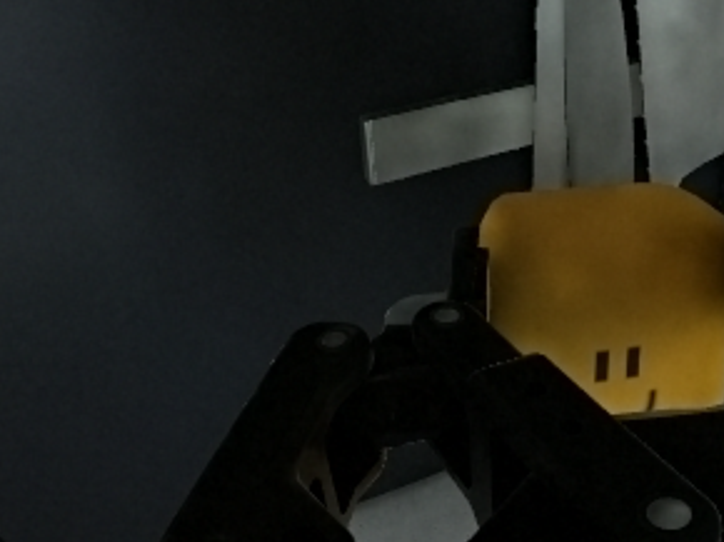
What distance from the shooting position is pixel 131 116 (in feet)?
0.983

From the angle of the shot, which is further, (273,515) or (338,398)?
(338,398)

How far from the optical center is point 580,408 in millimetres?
87

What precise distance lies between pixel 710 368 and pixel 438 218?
0.236 metres

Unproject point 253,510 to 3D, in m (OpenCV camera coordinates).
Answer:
(-0.014, 0.029, 0.083)

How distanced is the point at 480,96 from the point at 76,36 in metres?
0.193

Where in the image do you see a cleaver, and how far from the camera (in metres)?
(670,21), 0.351 metres

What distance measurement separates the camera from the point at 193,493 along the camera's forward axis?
87mm

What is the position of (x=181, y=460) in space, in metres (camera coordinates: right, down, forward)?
(-0.109, 0.113, 0.406)

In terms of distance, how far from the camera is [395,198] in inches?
14.43

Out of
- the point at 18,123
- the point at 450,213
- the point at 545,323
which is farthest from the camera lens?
the point at 450,213

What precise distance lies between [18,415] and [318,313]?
6.95 inches

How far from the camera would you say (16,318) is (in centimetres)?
32.8

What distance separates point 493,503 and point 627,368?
68mm

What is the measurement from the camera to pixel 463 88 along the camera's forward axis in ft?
1.138

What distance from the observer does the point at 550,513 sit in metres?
0.080

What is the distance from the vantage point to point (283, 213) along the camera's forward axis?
34.9 cm

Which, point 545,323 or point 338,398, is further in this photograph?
point 545,323
